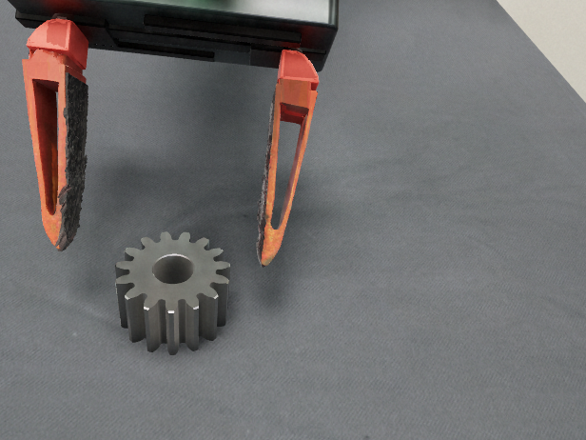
**Question:** Could you estimate how far point (428,326) is from the camera, in mm?
**Answer:** around 248 millimeters

**Question:** Can you estimate how far point (241,425) is from point (309,429), in mm?
**Answer:** around 24 millimeters

**Question:** Tell me the distance from the viewpoint to point (474,390). (Unit: mm)
**Answer:** around 226 millimeters

**Question:** Looking at this photo, is point (513,148) or point (309,429) farther from where the picture was taken?
**Answer:** point (513,148)

